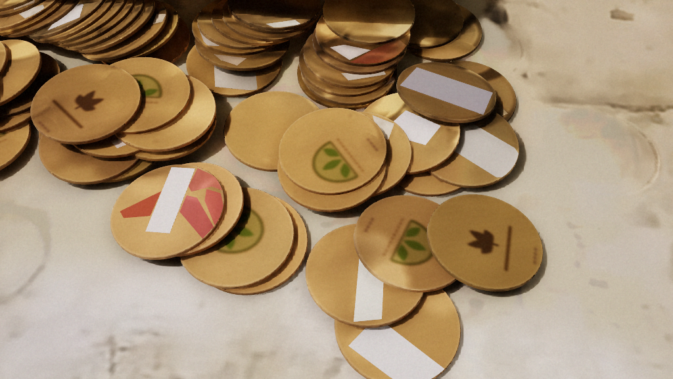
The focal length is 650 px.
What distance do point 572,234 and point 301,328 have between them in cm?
14.1

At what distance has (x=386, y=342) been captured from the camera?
0.918ft

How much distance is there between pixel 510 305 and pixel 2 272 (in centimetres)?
23.4

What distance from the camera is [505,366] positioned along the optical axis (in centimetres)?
27.8

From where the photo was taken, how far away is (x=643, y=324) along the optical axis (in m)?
0.291

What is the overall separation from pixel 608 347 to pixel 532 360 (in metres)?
0.036

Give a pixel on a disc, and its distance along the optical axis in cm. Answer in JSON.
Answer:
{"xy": [458, 239], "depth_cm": 30.7}

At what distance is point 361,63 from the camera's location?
36.4 centimetres

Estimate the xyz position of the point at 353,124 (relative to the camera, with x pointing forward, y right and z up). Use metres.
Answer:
(0.340, 0.009, 0.034)

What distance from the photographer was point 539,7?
1.371 feet

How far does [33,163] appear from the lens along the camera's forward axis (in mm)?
334

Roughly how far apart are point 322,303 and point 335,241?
0.034 m

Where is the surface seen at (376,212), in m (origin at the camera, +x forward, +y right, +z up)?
(0.316, 0.019, -0.011)

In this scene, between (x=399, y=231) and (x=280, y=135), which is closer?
(x=399, y=231)

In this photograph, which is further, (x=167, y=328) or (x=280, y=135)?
(x=280, y=135)

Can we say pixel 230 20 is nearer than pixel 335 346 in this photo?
No

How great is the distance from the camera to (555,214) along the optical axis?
324 millimetres

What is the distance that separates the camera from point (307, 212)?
32.1 cm
